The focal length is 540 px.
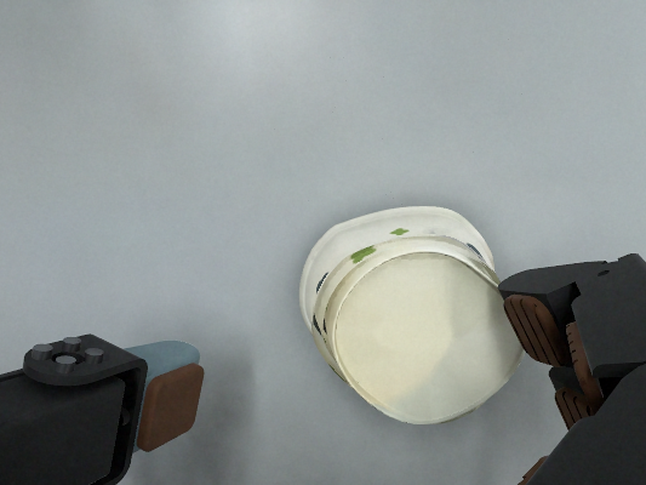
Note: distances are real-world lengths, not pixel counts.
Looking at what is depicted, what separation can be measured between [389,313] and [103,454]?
8.5 cm

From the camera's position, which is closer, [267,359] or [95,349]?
[95,349]

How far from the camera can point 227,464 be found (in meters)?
0.21

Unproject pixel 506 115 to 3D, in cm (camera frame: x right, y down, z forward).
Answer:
(6.0, -4.1, 17.5)

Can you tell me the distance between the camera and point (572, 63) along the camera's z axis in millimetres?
171

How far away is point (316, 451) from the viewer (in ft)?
0.68

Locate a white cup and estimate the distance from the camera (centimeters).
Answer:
(383, 278), 15.9 centimeters

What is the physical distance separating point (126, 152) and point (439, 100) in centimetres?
10.4

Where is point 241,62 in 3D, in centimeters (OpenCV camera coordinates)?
(-2.6, -5.7, 17.2)

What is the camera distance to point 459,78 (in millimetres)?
173

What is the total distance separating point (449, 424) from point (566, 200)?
0.09 metres

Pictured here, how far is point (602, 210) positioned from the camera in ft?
0.60

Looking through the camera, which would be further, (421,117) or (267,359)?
(267,359)

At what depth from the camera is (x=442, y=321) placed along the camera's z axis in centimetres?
16.2

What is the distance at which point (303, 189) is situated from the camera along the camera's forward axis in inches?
7.16

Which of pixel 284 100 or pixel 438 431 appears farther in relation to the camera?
pixel 438 431

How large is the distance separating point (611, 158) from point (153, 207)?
0.507 feet

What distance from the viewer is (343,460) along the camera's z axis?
0.21 meters
